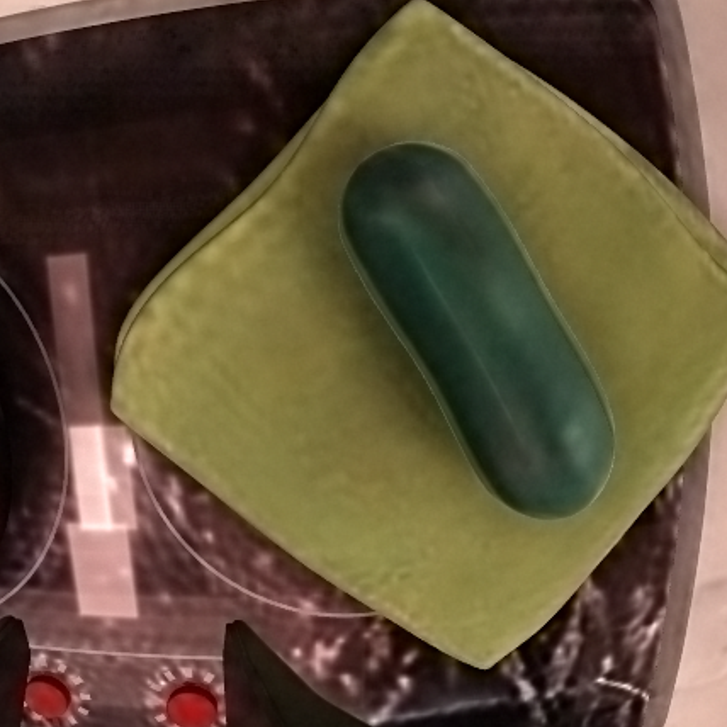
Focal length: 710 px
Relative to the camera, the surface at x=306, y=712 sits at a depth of 2.6 in.
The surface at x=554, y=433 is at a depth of 4.4 in.
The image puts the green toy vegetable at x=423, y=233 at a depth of 4.2 in.
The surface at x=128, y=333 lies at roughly 5.2 in from the camera.
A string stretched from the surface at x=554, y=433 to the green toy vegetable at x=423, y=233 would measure 1.5 in.
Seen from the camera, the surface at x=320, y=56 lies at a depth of 5.2 in.
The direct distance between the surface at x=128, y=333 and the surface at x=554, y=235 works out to 3.3 in.
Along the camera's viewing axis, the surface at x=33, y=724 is 6.1 in out.
